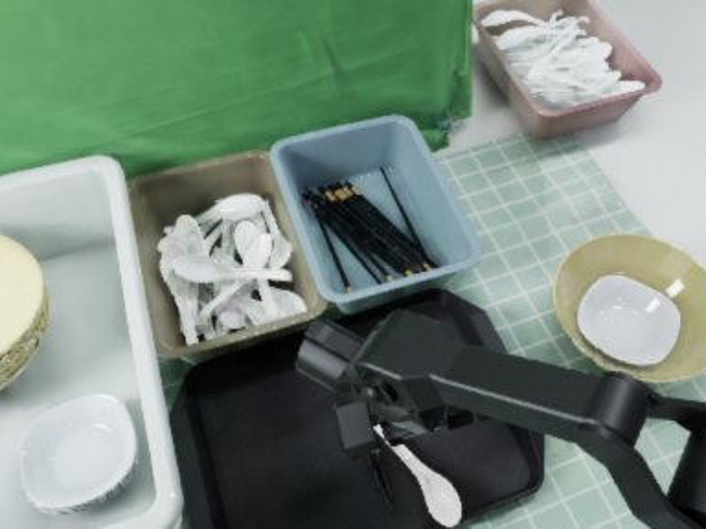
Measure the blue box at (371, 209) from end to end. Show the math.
Actual span ≈ 23.0 cm
Edges: (298, 237), (448, 181)
Apparent span = √((448 − 298)² + (237 − 181)²) = 160 px
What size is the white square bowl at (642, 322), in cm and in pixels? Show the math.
Actual span ≈ 12.7 cm
Edges: (583, 299), (674, 344)
Apparent span = √((674 − 583)² + (344 − 299)²) = 102 px
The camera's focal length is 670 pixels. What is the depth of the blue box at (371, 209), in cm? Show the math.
Distance from the camera = focal length × actual span ÷ apparent span = 670 × 23.0 ÷ 160 = 96.3 cm
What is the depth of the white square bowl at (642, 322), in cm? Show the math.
Distance from the camera = focal length × actual span ÷ apparent span = 670 × 12.7 ÷ 102 = 83.4 cm
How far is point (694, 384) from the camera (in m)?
0.875
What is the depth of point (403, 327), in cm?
54.8
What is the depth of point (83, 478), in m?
0.767
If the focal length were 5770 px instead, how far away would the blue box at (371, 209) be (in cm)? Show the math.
Distance from the camera = focal length × actual span ÷ apparent span = 5770 × 23.0 ÷ 160 = 829.4 cm
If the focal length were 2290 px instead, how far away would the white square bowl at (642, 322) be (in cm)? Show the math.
Distance from the camera = focal length × actual span ÷ apparent span = 2290 × 12.7 ÷ 102 = 285.1 cm
